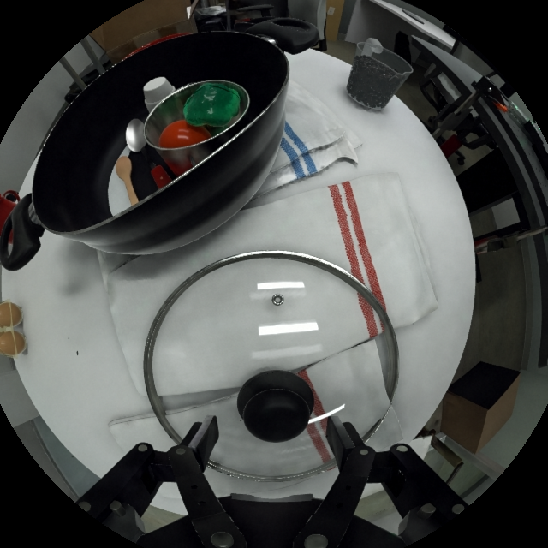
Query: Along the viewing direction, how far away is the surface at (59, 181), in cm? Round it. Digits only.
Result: 12
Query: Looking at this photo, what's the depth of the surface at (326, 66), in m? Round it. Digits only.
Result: 0.23
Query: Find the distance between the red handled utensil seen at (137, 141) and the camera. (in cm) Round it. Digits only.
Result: 19
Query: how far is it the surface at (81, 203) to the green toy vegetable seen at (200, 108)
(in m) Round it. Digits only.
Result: 0.17
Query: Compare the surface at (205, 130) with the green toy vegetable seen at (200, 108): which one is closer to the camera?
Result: green toy vegetable seen at (200, 108)
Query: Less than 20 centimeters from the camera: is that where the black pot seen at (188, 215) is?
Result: Yes
